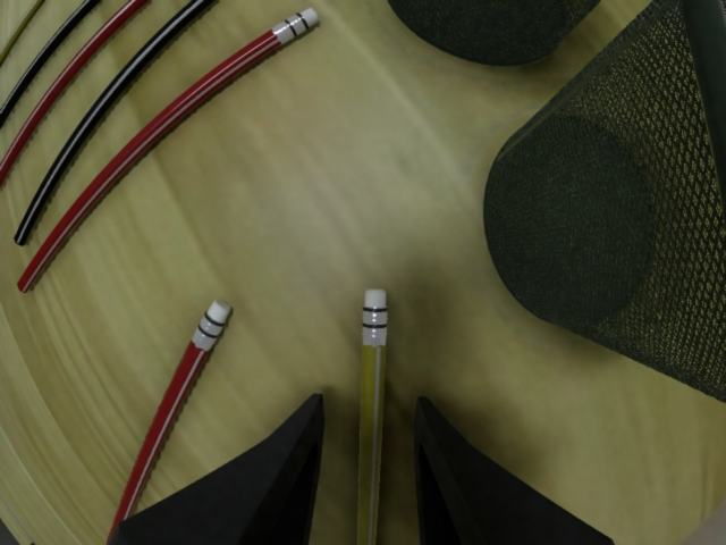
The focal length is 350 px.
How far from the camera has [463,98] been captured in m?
0.11

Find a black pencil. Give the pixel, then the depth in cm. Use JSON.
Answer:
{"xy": [27, 77], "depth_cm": 10.7}

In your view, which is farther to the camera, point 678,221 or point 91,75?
point 91,75

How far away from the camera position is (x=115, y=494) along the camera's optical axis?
0.12 meters

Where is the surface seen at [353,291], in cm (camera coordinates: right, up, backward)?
(-0.3, -0.6, -11.3)

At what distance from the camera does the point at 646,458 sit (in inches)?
4.49

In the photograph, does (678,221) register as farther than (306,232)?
No

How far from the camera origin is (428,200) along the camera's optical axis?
0.11 metres

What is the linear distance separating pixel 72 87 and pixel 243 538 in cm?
19.5

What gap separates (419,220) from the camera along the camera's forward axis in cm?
11.1

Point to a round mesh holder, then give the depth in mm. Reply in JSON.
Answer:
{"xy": [538, 189], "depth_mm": 67}

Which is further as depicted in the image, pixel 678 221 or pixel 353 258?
pixel 353 258

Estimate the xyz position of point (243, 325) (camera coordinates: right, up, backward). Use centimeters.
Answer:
(-4.1, -1.8, -11.5)

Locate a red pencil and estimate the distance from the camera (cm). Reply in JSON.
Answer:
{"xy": [213, 76], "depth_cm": 10.3}

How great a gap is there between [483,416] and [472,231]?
0.07m

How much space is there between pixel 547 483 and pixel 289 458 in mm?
119

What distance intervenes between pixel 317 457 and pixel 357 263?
0.202 ft

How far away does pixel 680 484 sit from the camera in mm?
115

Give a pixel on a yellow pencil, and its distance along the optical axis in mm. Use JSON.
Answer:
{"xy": [368, 469], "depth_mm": 110}

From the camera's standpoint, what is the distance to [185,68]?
0.362 ft

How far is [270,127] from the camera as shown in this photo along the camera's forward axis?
0.11 m
